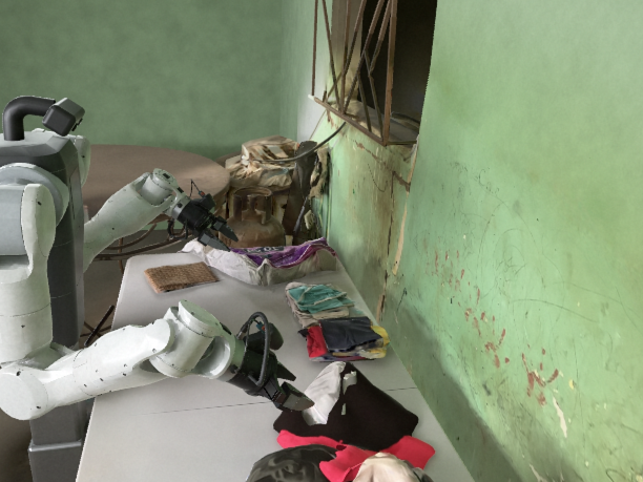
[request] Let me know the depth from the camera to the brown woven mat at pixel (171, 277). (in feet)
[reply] 6.0
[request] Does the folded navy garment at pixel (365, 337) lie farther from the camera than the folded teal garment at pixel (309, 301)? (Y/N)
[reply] N
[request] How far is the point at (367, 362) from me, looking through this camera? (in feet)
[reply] 4.7
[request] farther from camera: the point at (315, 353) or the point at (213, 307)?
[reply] point at (213, 307)
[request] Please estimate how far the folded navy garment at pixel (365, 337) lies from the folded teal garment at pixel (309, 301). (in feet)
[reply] 0.9
